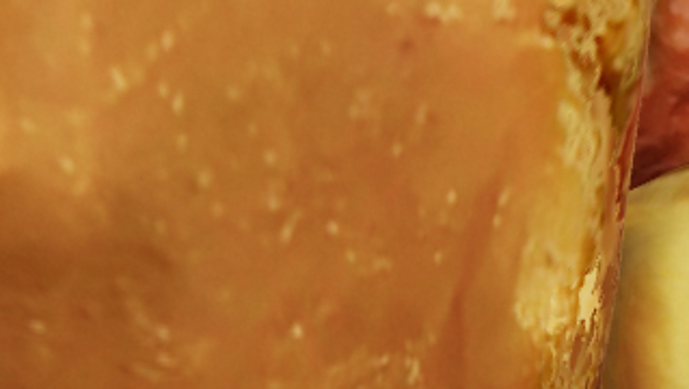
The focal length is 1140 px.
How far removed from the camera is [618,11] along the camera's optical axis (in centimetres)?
14.9

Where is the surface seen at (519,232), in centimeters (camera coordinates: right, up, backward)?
(2.3, -0.5, -15.2)

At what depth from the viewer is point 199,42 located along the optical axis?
0.135 meters

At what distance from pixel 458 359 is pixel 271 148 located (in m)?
0.038

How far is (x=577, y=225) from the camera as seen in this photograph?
156mm

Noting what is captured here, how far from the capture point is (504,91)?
0.148 m

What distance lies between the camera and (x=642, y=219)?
7.05 inches

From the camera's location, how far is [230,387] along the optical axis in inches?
5.15

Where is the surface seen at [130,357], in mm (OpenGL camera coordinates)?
(-25, -19, -130)

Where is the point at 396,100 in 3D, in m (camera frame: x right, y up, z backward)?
(0.006, 0.012, -0.144)

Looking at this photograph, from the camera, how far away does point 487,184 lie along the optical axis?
149 millimetres

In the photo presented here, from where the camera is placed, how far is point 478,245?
5.87 inches

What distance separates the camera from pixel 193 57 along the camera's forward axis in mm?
134
